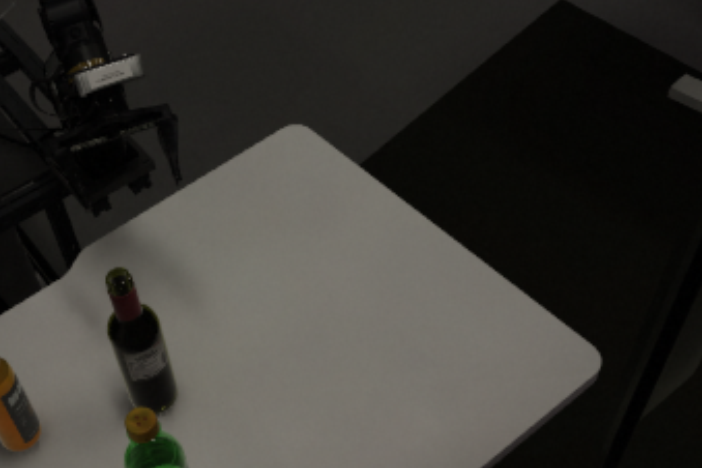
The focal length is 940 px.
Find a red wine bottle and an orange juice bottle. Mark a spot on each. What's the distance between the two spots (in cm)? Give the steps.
Red wine bottle: pixel (131, 334), depth ≈ 103.6 cm
Orange juice bottle: pixel (3, 411), depth ≈ 107.1 cm
Gap across the image ≈ 17.4 cm
Depth gap = 107.1 − 103.6 = 3.5 cm
Distance = √(gap across the image² + depth gap²) = √(17.4² + 3.5²) = 17.7 cm
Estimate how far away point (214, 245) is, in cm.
132.4
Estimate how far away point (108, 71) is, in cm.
100.6
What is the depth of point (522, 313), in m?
1.199
